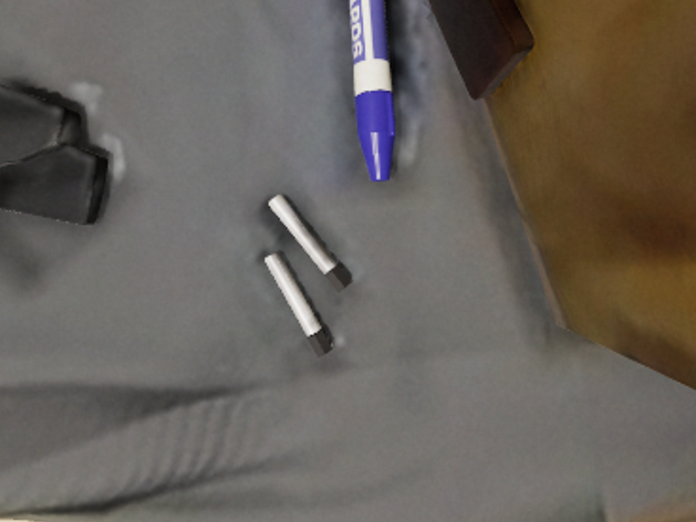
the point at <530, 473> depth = 19 cm
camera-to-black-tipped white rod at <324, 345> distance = 18 cm
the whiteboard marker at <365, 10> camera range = 16 cm
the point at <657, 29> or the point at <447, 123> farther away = the point at <447, 123>
